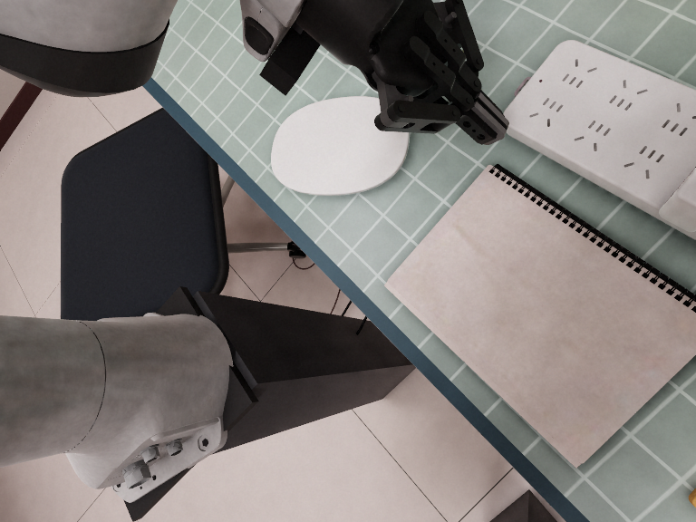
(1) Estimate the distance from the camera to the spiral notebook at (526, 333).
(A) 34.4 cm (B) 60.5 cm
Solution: A
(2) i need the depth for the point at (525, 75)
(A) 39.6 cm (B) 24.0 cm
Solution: A
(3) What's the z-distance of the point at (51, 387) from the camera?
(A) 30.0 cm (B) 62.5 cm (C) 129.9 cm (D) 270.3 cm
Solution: A
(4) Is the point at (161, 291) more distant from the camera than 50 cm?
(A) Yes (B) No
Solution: A
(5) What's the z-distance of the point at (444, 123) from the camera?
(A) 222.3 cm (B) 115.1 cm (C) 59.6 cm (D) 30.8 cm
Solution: D
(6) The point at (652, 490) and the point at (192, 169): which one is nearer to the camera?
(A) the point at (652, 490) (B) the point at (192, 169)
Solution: A
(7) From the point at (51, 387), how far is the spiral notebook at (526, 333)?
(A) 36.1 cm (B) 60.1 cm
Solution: A
